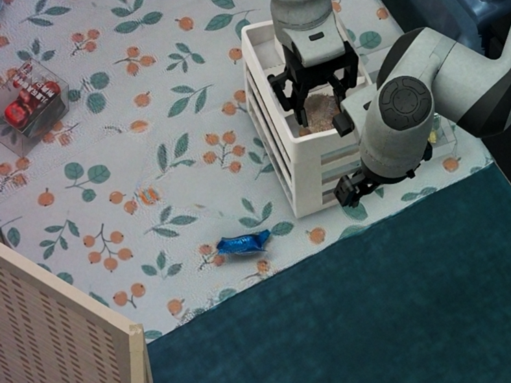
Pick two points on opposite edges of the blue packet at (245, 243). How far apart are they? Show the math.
Real size ≈ 7.3 cm
Endpoints: (218, 249), (265, 240)
Size in the image = √((265 - 218)² + (249 - 240)²) = 48 px
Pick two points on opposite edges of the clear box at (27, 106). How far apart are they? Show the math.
Real size ≈ 10.7 cm
Endpoints: (4, 84), (51, 129)
Size in the image = √((51 - 4)² + (129 - 84)²) = 65 px
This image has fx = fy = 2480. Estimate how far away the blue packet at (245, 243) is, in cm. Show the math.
Depth = focal length · real size / size in the image = 2480 · 7.3 / 48 = 377.2 cm
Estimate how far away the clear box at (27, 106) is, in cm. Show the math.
Depth = focal length · real size / size in the image = 2480 · 10.7 / 65 = 408.2 cm
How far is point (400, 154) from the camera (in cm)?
325.2
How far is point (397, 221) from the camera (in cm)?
384.2
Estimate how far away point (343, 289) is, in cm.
378.9
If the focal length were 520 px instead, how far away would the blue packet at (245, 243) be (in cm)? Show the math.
Depth = focal length · real size / size in the image = 520 · 7.3 / 48 = 79.1 cm
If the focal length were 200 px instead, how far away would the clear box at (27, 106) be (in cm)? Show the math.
Depth = focal length · real size / size in the image = 200 · 10.7 / 65 = 32.9 cm
